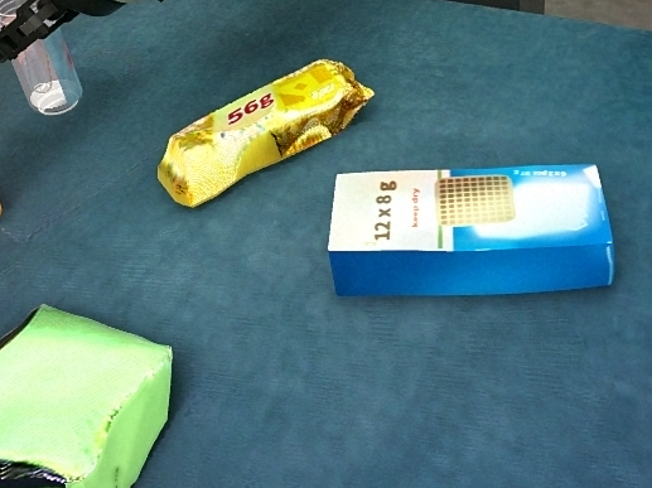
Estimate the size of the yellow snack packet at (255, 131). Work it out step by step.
Physical size ~ 20.5 cm
Edges: (161, 181), (356, 80)
Size in the image = sqrt((356 - 161)**2 + (181 - 80)**2) = 220 px
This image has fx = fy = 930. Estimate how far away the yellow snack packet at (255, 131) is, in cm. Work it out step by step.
Depth = focal length * physical size / size in the image = 930 * 20.5 / 220 = 86.7 cm
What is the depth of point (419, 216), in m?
0.731
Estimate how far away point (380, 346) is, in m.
0.706
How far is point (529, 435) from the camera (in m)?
0.640
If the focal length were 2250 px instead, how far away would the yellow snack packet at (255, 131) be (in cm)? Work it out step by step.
Depth = focal length * physical size / size in the image = 2250 * 20.5 / 220 = 209.7 cm
